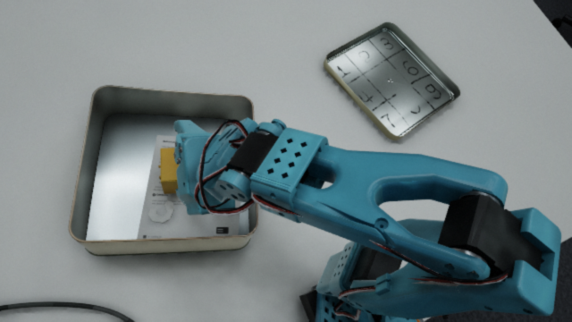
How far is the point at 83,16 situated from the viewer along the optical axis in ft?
1.575

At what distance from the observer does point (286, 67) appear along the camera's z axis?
0.530 m

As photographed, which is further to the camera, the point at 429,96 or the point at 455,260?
the point at 429,96

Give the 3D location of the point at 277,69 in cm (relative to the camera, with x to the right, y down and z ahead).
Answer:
(-1.3, -13.6, 52.4)

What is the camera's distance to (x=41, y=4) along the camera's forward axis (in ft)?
1.547

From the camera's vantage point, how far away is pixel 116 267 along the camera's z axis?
1.195 feet

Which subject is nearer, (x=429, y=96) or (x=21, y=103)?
(x=21, y=103)

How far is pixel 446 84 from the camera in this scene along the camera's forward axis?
1.944 feet

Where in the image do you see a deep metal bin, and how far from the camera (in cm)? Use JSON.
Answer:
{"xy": [98, 182], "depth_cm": 39.1}

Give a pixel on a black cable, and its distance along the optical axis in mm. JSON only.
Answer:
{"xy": [52, 304], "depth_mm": 331}

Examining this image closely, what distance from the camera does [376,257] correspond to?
27.7 cm

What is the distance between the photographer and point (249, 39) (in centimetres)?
53.5

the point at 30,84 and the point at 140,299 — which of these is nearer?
the point at 140,299

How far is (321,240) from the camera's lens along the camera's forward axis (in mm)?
431

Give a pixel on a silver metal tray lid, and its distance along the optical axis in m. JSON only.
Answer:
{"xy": [379, 61], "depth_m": 0.581}

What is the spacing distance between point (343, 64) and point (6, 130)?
0.452m

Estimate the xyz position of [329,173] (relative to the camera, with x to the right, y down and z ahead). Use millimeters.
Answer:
(27, 8, 221)

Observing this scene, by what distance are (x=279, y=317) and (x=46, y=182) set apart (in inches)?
11.52

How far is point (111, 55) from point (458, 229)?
463 mm

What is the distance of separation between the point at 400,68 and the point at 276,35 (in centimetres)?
21.3
